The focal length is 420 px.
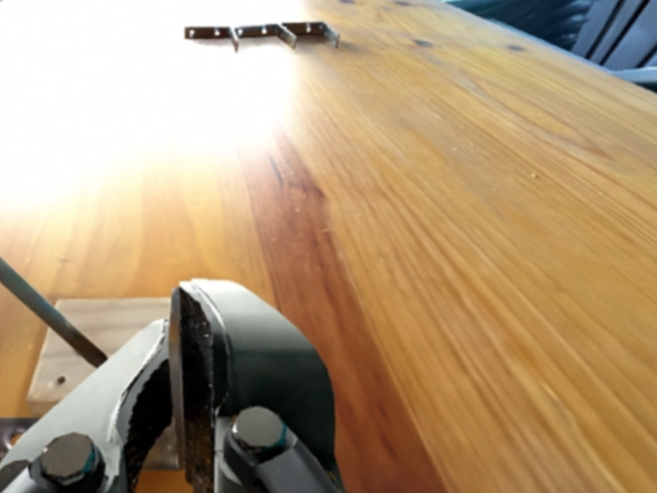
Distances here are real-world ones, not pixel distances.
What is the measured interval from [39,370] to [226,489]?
12.6cm

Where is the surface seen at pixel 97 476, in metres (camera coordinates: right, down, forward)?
(-0.033, 0.033, 0.054)

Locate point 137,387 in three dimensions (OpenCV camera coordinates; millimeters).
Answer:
(-39, 28, 77)

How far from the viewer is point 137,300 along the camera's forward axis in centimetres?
17.5

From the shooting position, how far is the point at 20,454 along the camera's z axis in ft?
0.20

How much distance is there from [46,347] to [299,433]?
132mm

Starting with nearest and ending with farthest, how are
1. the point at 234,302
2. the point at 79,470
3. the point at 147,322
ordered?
the point at 79,470, the point at 234,302, the point at 147,322

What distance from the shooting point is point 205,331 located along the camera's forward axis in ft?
0.24

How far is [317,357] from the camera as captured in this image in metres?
0.07

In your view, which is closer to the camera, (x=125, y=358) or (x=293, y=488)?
(x=293, y=488)

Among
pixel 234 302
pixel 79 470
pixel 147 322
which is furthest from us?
pixel 147 322

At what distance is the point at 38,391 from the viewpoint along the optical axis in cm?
13.4

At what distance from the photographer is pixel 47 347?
147mm

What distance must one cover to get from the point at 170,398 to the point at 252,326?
0.120 feet

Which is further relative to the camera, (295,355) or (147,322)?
(147,322)

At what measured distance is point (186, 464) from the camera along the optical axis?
0.333ft

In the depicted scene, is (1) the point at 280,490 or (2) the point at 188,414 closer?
(1) the point at 280,490

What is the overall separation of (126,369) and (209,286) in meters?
0.03

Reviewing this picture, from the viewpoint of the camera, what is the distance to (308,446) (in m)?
0.07

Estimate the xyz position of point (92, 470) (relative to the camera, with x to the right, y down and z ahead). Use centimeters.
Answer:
(-3.4, 3.2, 5.4)

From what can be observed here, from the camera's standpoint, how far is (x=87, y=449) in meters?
0.06

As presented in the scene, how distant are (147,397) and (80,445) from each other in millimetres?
27

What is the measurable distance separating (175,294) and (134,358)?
0.02 meters
